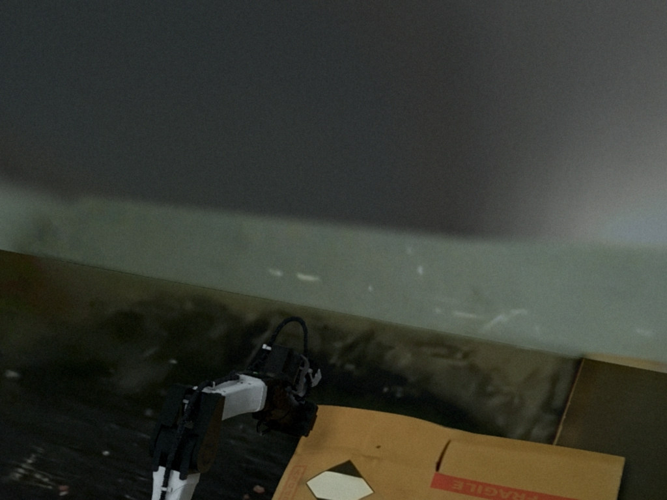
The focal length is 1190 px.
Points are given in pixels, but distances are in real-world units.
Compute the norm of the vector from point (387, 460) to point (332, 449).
0.11 metres
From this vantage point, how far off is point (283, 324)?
2.22 metres
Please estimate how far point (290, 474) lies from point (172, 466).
0.43 metres
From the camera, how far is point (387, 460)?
2.29 metres
